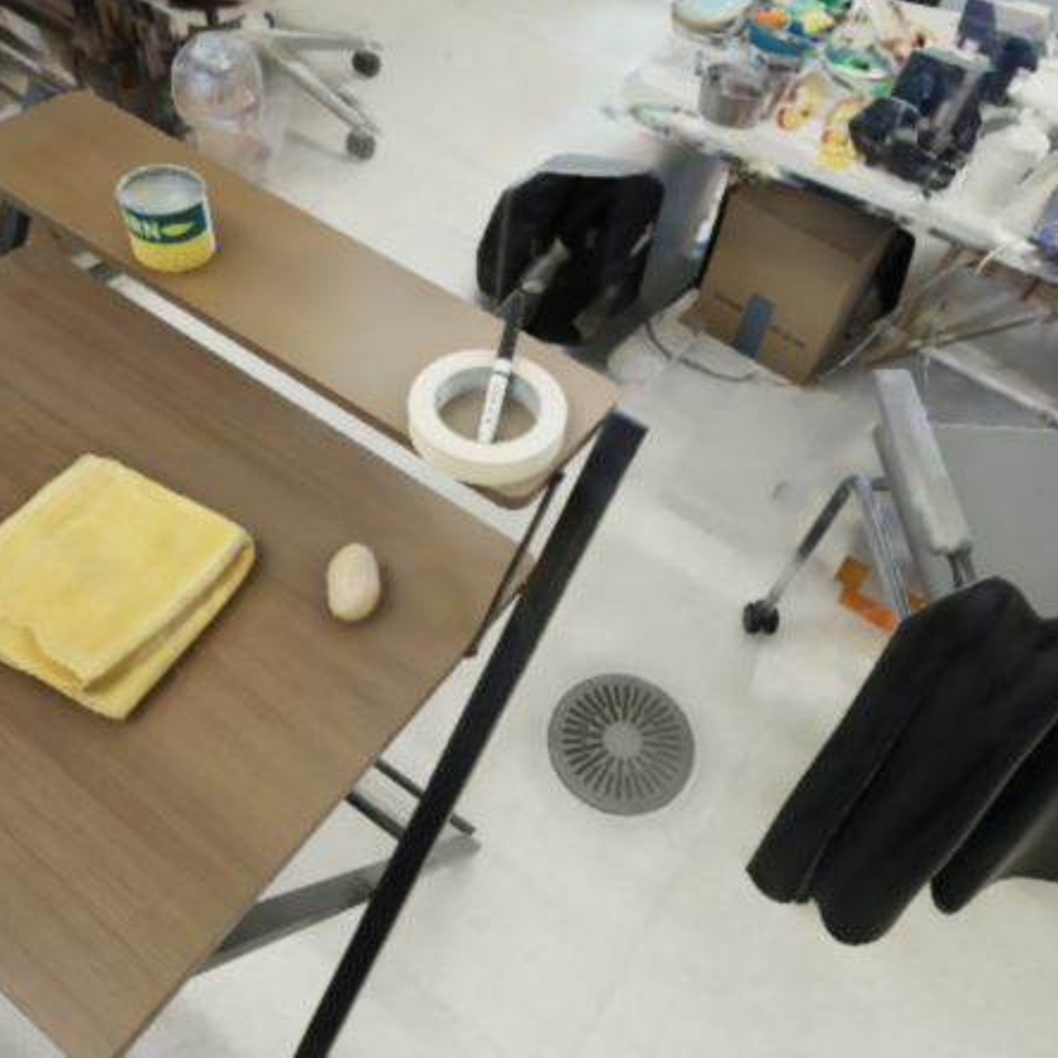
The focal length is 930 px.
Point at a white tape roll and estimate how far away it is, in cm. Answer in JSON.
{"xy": [508, 470], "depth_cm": 64.7}
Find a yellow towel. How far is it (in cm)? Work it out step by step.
Position in the image: (148, 577)
Edge pixels: (39, 678), (145, 479)
Span in the image = sqrt((145 - 39)^2 + (678 - 479)^2) = 225 px
Physical span ≈ 17.2 cm
Distance = focal length * physical span / span in the image = 930 * 17.2 / 225 = 71.1 cm
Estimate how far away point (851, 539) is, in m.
1.75
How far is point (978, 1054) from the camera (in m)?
1.24
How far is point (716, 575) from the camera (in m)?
1.66
